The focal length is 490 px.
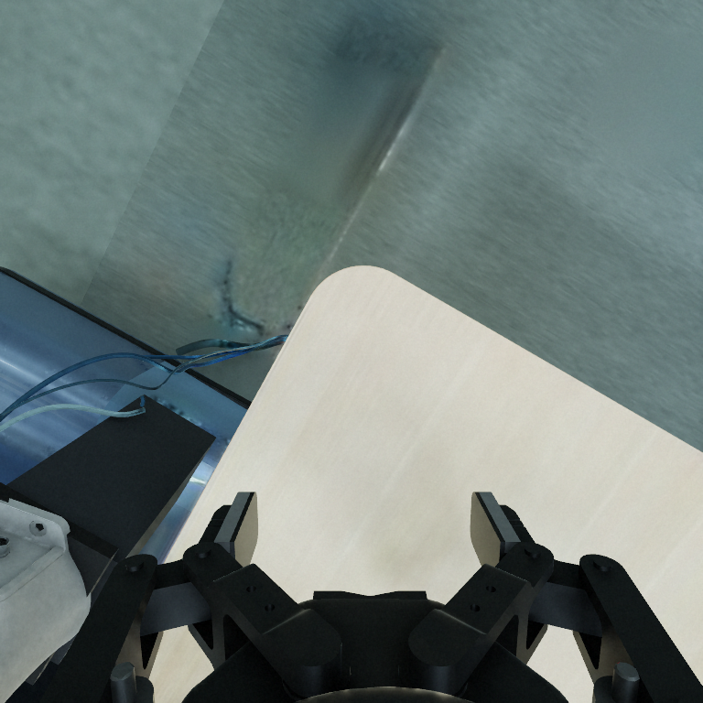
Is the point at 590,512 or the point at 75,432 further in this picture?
the point at 75,432

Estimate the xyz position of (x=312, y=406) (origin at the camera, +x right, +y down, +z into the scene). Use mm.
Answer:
(-36, 51, 452)

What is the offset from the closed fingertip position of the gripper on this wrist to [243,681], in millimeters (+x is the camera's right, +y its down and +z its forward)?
(-28, 8, -96)

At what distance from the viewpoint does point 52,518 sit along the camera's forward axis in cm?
45.8

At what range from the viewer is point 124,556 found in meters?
0.50

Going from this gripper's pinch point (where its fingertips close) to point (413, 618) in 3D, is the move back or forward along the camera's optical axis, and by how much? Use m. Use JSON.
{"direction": "back", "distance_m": 0.077}

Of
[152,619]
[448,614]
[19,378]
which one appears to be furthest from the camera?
[19,378]

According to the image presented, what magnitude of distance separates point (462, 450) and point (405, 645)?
358mm

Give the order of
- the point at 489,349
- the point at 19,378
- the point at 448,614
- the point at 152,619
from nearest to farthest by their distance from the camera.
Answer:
the point at 448,614, the point at 152,619, the point at 489,349, the point at 19,378

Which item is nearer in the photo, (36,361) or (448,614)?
(448,614)

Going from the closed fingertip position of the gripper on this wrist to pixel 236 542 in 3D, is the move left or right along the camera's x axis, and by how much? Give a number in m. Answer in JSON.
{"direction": "left", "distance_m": 0.043}

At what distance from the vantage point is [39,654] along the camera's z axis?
0.42 meters

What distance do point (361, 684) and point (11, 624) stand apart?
0.43m

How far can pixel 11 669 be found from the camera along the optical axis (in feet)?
1.28

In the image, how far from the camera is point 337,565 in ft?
1.59

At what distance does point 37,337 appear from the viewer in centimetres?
82.7

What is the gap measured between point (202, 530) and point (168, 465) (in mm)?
230

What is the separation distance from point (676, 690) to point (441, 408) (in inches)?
13.83

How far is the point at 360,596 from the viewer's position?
0.13 m

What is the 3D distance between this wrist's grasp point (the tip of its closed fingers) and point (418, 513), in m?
0.29

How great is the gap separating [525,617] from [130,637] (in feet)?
0.33

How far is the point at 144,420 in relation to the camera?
0.74 meters

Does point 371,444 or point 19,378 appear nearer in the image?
point 371,444

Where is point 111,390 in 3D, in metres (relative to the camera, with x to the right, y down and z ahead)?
(-0.406, 0.066, 0.823)

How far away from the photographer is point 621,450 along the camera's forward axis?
1.507 ft

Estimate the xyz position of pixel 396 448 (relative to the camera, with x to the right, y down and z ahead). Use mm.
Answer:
(43, 91, 460)

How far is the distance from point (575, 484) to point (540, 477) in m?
0.04
